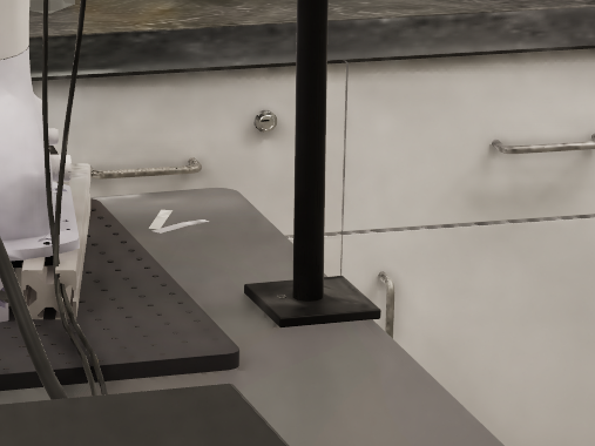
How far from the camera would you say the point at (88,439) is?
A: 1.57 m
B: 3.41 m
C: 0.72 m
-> B
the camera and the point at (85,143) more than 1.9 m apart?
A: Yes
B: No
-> A
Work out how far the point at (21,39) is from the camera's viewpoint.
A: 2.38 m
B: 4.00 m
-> B
